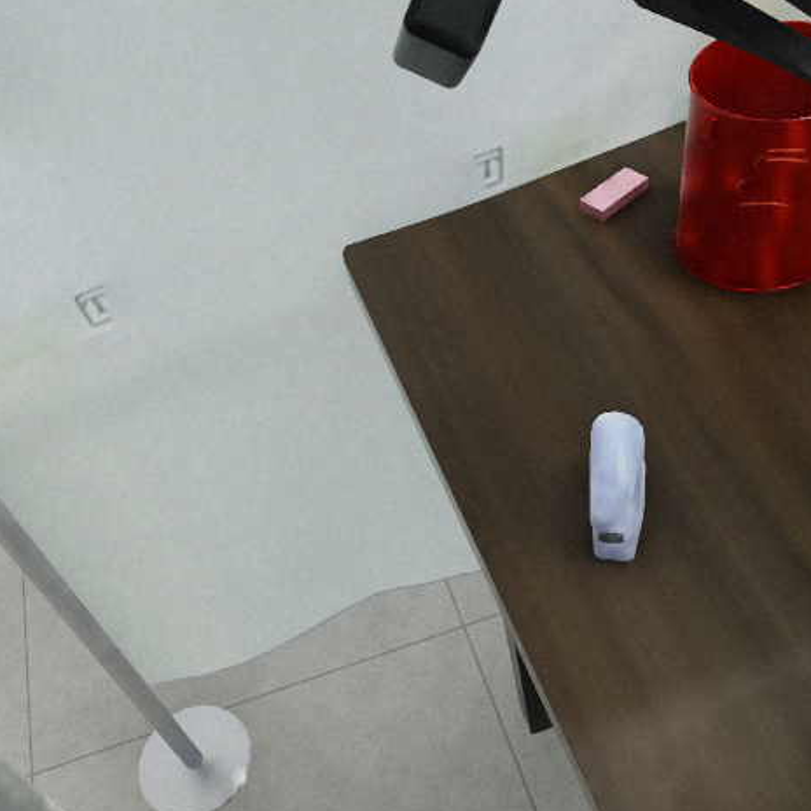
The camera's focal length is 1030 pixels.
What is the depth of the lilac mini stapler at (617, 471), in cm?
52.6
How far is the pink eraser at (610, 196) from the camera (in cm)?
70.7
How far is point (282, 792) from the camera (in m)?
1.259
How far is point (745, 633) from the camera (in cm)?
48.3
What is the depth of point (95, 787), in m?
1.316
